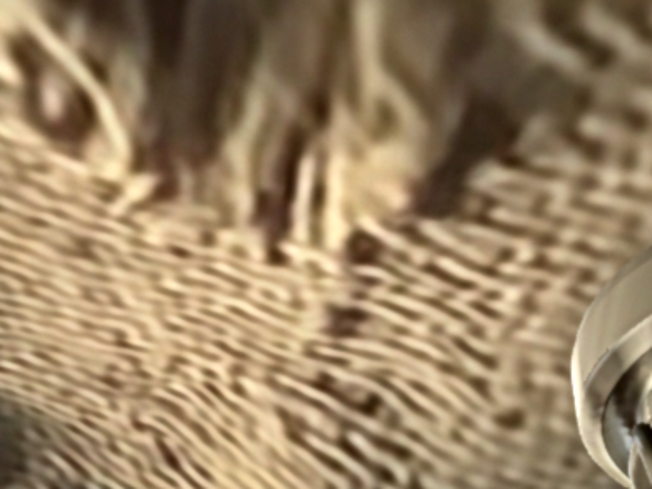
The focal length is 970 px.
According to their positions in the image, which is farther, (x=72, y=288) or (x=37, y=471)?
(x=37, y=471)

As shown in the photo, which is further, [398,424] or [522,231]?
[398,424]

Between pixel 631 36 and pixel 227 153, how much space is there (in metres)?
0.044

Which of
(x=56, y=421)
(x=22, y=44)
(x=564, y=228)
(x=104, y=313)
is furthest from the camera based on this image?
(x=56, y=421)

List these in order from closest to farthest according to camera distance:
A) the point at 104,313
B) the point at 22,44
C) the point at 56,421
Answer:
the point at 22,44 < the point at 104,313 < the point at 56,421

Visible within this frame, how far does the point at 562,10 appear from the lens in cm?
9.7

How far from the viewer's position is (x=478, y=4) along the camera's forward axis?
9.6cm

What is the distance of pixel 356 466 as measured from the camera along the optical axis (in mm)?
153

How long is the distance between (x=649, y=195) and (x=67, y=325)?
0.083 metres

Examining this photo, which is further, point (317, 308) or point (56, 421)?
point (56, 421)

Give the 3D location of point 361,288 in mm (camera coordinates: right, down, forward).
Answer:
(5, 6, 128)

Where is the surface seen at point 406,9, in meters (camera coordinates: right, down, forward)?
(0.008, -0.023, 0.095)

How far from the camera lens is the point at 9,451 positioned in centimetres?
17.3

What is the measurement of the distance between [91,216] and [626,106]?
0.207ft

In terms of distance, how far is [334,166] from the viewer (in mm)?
108

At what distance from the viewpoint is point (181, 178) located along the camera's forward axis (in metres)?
0.109

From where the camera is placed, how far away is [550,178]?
0.367ft

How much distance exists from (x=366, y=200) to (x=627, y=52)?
31 millimetres

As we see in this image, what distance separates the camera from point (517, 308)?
5.10 inches

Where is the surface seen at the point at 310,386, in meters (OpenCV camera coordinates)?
(-0.002, 0.021, 0.146)

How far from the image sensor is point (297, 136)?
0.347 ft

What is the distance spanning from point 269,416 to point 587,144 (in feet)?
0.226
